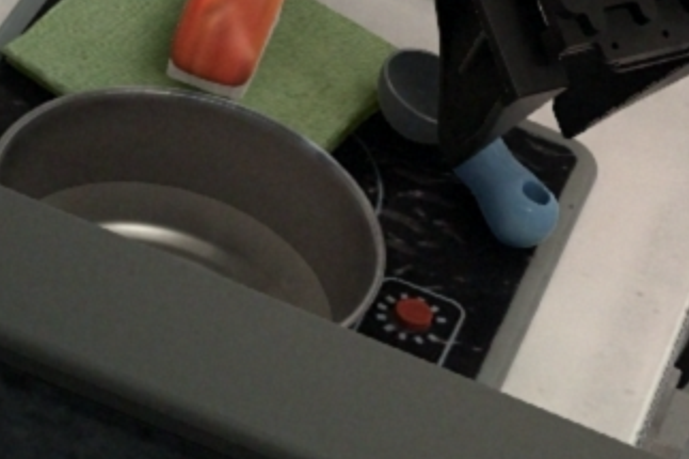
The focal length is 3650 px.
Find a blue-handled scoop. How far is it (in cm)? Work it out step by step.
Position in the image: (525, 214)
Endpoints: (483, 215), (537, 178)
Size in pixels = sqrt((537 - 483)^2 + (215 - 178)^2) = 65 px
Actual size: about 2.1 cm
Distance = focal length * actual size / size in pixels = 3650 * 2.1 / 65 = 117.9 cm
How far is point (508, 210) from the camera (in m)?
1.167
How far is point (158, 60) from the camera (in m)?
1.188
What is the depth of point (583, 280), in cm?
118.4
